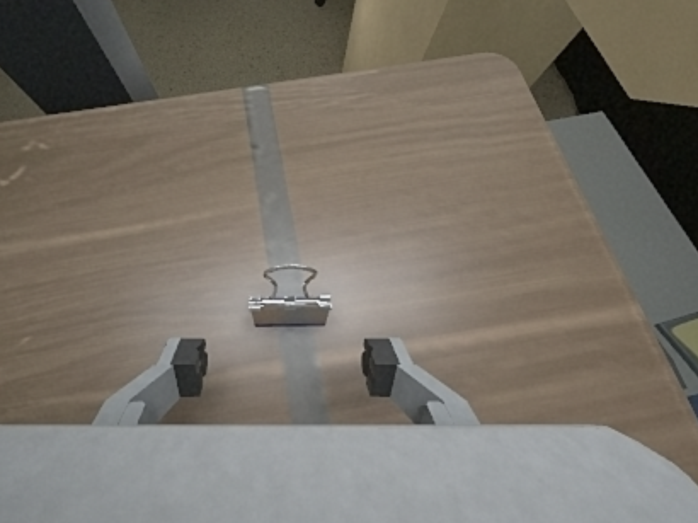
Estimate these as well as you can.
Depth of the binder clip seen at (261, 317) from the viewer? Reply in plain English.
The camera is 18.3 centimeters from the binder clip seen at (261, 317).

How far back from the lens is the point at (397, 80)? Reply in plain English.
The camera is 27.8 centimeters from the point at (397, 80).

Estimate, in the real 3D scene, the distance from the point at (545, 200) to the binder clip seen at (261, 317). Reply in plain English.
21.7 centimeters

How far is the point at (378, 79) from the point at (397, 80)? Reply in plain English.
1.5 centimeters

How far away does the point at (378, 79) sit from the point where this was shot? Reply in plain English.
Close to 27.5 centimeters.

